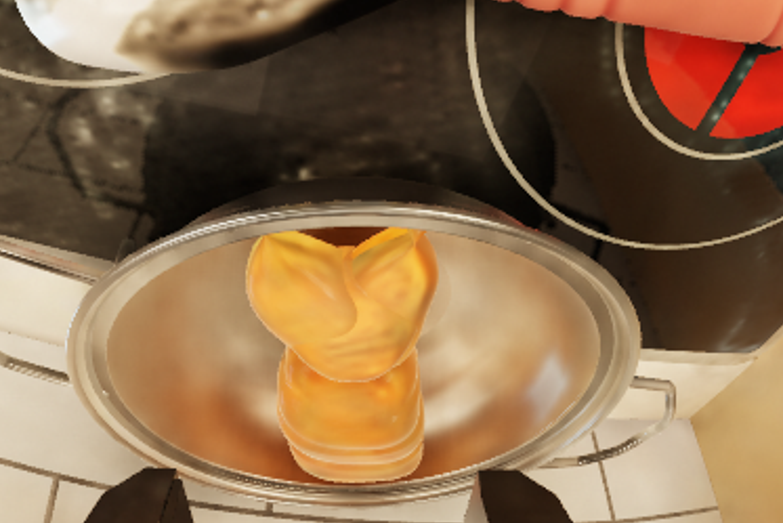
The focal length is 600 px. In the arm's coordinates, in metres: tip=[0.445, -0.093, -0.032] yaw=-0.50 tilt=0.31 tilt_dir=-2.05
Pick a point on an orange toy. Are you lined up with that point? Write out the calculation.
Orange toy: at (336, 423)
Spot straight below the gripper: (331, 424)
Error right in the picture ≈ 0.001 m
Error up in the picture ≈ 0.000 m
Picture right, in the arm's axes = (cos(yaw), sin(yaw)) = (cos(-0.50), sin(-0.50)) = (0.878, -0.479)
Picture up, in the arm's axes = (-sin(yaw), cos(yaw)) = (0.479, 0.878)
Move = error right × picture right + error up × picture up = 0.001 × (0.878, -0.479) + 0.000 × (0.479, 0.878) = (0.001, 0.000) m
Goal = tip + move = (0.445, -0.093) + (0.001, 0.000) = (0.446, -0.093) m
Length of the move = √(0.001² + 0.000²) = 0.001 m
Lined up (within 0.02 m)? 0.001 < 0.02, so yes
